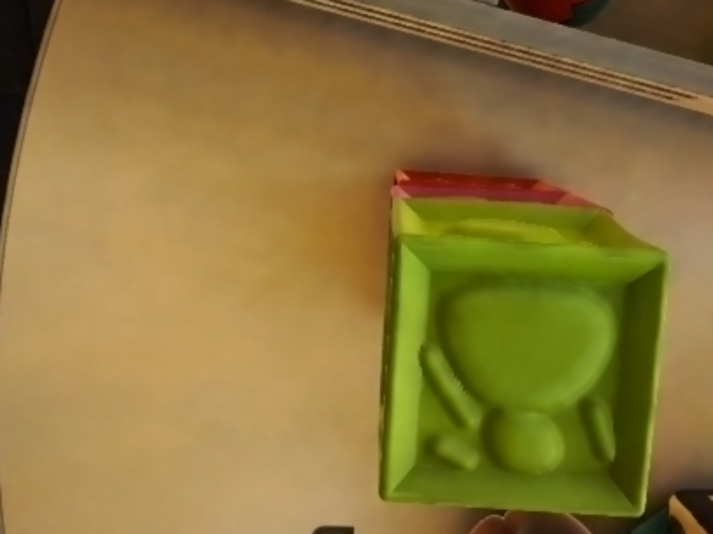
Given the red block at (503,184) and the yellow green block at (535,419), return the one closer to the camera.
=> The yellow green block.
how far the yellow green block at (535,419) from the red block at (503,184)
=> 14.9 cm.
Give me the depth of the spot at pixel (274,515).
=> 36.9 cm.
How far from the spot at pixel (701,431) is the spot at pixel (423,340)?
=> 20.7 cm.
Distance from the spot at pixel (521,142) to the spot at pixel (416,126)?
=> 3.8 cm.
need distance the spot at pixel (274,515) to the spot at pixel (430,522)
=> 5.9 cm.
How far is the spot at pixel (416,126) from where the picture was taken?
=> 34.5 cm.
